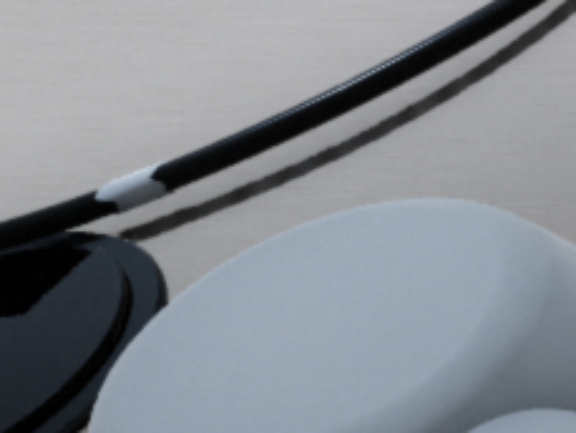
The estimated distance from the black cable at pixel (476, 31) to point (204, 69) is 72 mm.
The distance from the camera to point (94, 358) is 506 mm.
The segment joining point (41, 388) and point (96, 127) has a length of 102 mm.
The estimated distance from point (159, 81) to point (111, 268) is 80 mm.
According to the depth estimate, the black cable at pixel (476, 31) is 545 mm from the camera.
